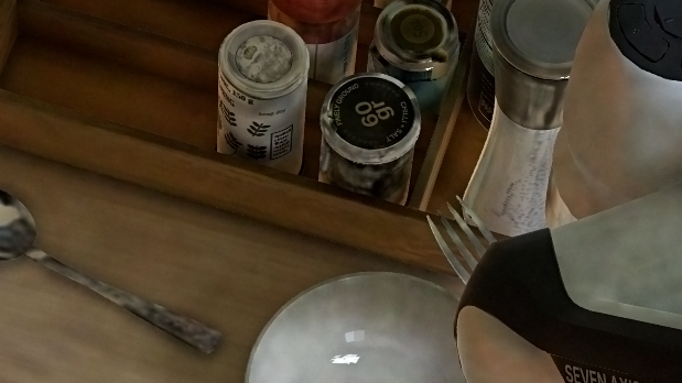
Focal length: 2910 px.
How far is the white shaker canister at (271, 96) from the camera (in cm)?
158.7
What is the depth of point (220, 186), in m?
1.639
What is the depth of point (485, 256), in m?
1.190
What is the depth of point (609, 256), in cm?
116.3
